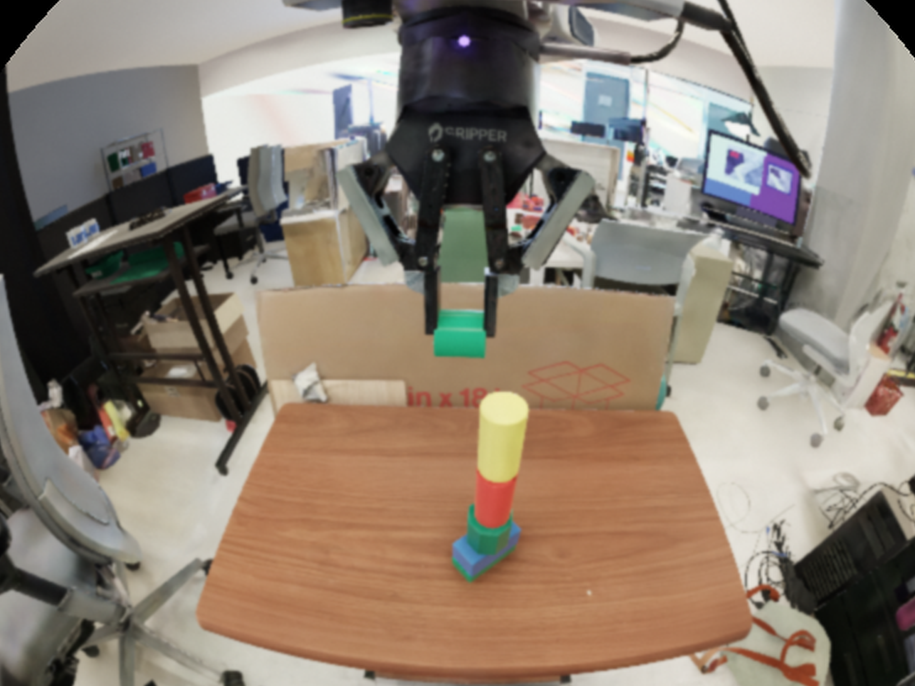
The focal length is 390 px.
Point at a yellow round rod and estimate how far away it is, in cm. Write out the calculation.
Location: (505, 439)
Edge pixels: (479, 436), (524, 438)
Size in pixels = sqrt((524 - 479)**2 + (438 - 436)**2) = 45 px
True size ~ 2.9 cm
Depth = focal length * true size / size in pixels = 390 * 2.9 / 45 = 25.1 cm
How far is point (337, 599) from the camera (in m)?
0.326
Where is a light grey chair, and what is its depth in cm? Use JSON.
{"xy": [851, 357], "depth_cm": 106.2}
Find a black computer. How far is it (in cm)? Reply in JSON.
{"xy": [853, 530], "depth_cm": 69.6}
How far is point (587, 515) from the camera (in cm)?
40.1
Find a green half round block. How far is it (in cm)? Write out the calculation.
Location: (461, 328)
Edge pixels: (434, 333), (485, 333)
Size in pixels = 485 - 434 = 51 px
True size ~ 2.9 cm
Depth = focal length * true size / size in pixels = 390 * 2.9 / 51 = 22.2 cm
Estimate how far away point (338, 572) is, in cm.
34.9
